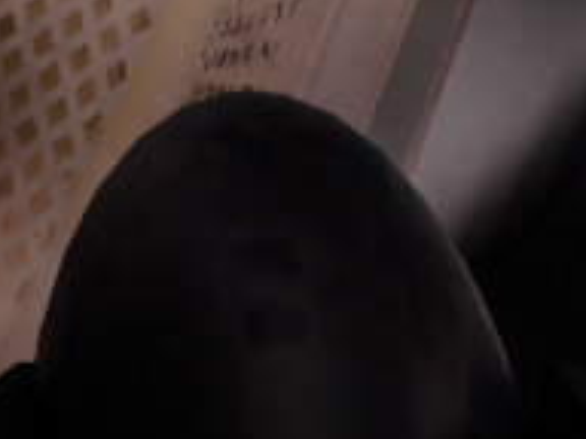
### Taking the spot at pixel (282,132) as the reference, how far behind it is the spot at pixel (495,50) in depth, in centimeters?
by 24.1 centimeters

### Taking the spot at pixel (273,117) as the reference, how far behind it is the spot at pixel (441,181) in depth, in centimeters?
by 23.9 centimeters

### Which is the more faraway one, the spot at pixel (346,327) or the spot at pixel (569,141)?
I think the spot at pixel (569,141).

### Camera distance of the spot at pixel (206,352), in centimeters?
Approximately 8.1 centimeters.

